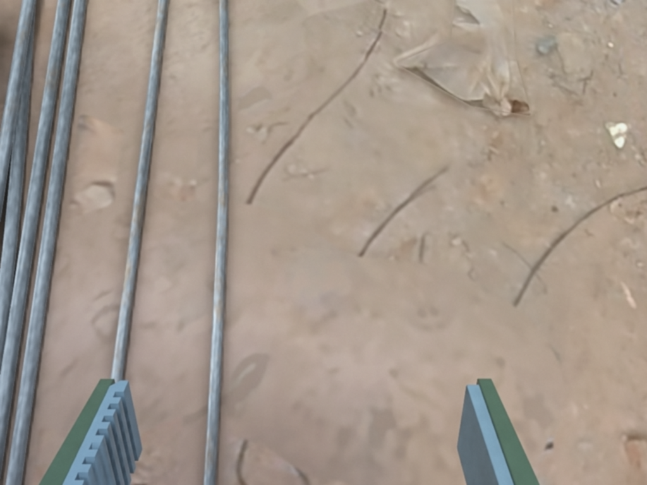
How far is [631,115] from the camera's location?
486mm

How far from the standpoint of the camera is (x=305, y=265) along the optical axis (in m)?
0.445

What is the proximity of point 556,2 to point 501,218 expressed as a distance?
219 millimetres

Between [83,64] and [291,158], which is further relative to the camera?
[83,64]

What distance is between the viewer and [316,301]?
43.6 centimetres

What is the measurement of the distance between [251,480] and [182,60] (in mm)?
346

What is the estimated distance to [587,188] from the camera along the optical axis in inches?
18.36

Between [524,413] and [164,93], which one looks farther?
[164,93]

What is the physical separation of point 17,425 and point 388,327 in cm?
27.2

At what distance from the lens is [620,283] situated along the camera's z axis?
0.444 meters

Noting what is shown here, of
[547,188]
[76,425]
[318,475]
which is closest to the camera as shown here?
[76,425]

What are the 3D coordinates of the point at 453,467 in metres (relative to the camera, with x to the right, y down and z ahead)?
(0.091, 0.158, 0.402)

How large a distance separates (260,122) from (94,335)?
213 millimetres

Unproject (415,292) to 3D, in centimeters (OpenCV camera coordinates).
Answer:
(7.0, 3.8, 43.9)

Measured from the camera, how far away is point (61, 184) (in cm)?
45.7

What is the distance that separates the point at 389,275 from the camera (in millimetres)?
443

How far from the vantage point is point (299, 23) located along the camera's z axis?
51.0 centimetres
